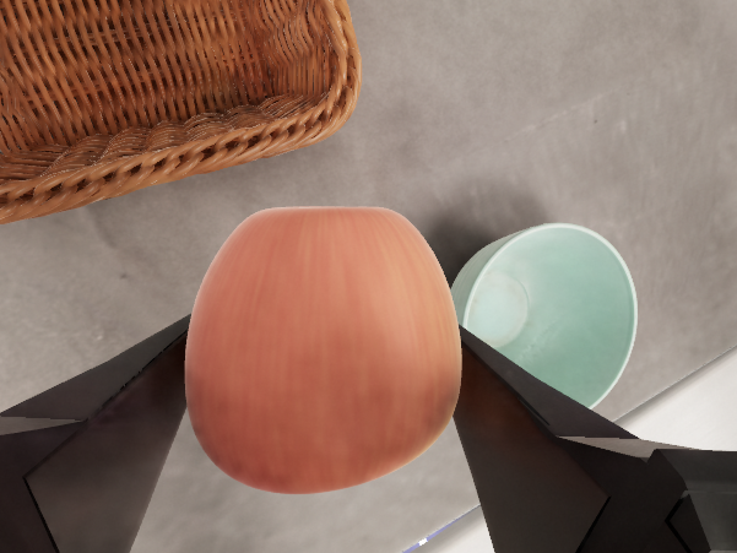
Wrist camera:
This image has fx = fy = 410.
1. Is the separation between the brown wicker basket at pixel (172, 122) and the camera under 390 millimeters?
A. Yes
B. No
A
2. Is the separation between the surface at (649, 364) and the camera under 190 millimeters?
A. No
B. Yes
A
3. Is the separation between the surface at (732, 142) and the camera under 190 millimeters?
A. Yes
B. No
B
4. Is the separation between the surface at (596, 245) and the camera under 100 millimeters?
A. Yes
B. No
B
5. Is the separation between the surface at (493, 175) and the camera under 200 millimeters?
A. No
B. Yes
A
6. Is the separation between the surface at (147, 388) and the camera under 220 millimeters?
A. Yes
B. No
A
